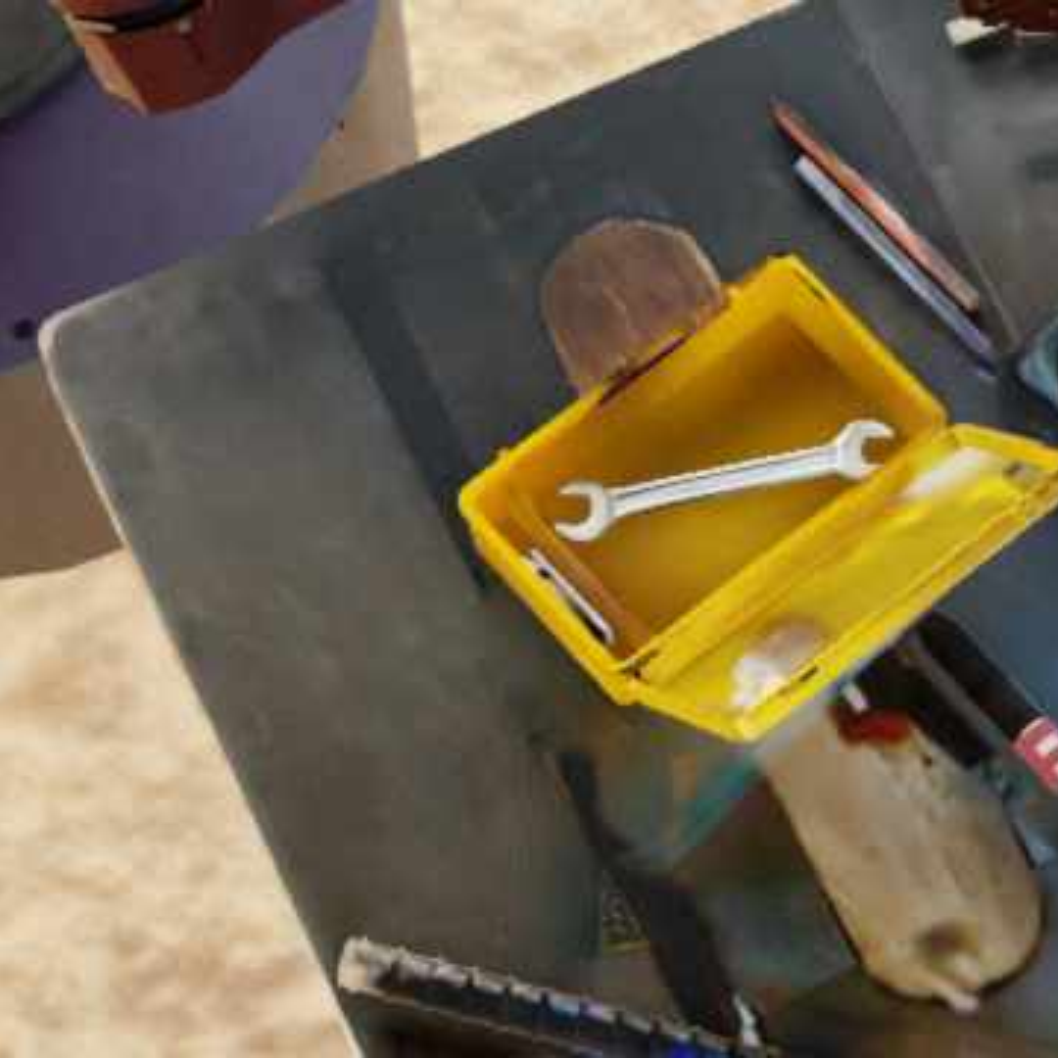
I'd like to know the width of the yellow plastic box near (703, 650).
=> Close to 0.6 ft.
What is the distance between the large silver wrench near (674, 495) and the grey pencil near (903, 265), measured point to point?
=> About 0.5 ft apart.
